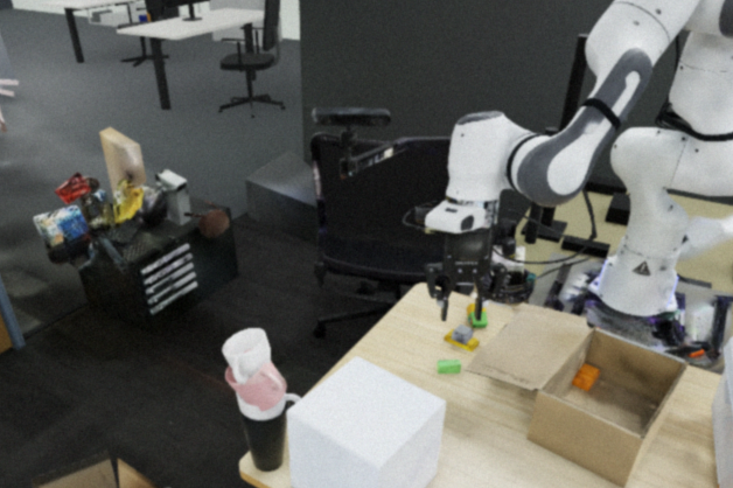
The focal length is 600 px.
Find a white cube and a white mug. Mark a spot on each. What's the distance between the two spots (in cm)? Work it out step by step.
White cube: pixel (376, 418), depth ~ 82.4 cm
White mug: pixel (245, 337), depth ~ 86.6 cm
Difference across the image ~ 21.6 cm
Depth difference = 86.6 - 82.4 = 4.2 cm
Straight-line distance = sqrt(difference across the image**2 + depth difference**2) = sqrt(21.6**2 + 4.2**2) = 22.0 cm
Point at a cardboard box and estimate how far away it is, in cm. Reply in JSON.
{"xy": [608, 445], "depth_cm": 90.2}
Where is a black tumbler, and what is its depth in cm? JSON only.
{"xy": [259, 438], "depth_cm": 89.9}
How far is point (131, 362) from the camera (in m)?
2.541
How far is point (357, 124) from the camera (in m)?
1.325
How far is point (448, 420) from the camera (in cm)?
104.5
